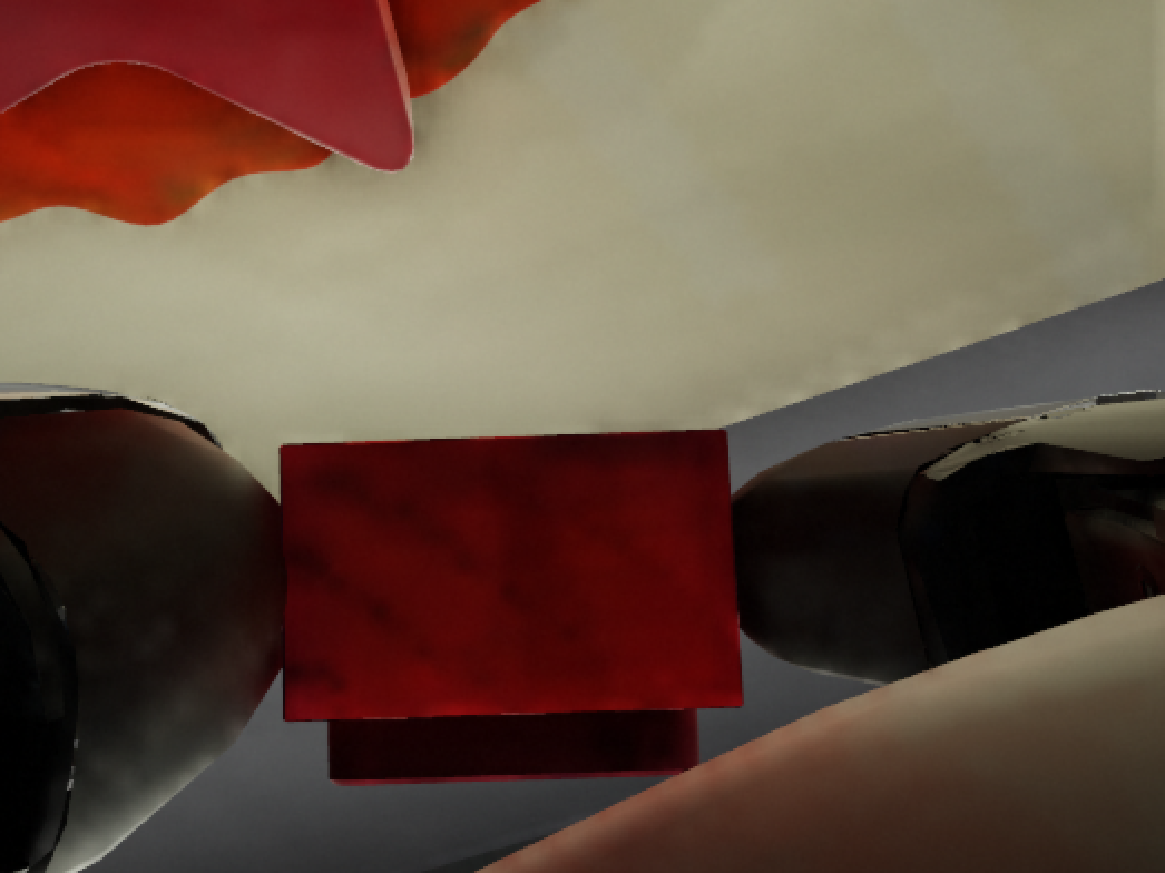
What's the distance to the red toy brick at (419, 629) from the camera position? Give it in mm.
115
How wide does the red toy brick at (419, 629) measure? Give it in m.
0.032
